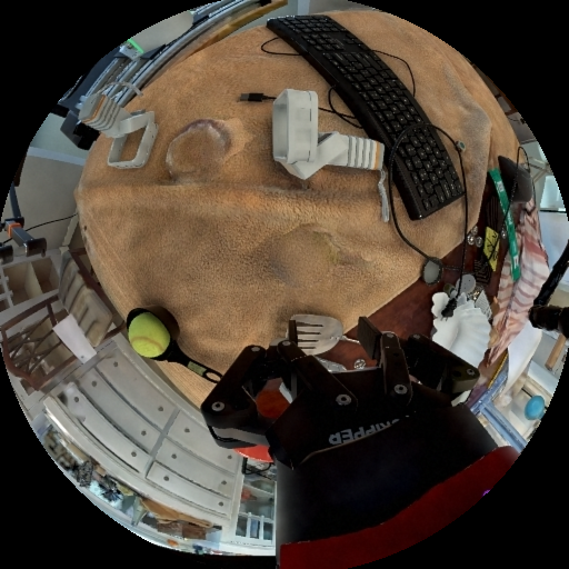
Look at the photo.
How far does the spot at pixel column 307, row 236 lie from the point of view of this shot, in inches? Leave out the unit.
9.3
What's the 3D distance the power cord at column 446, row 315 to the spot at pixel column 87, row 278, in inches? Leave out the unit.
51.5
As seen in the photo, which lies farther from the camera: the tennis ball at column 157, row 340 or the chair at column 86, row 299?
chair
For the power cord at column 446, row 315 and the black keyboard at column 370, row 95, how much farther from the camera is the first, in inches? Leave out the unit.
3.4
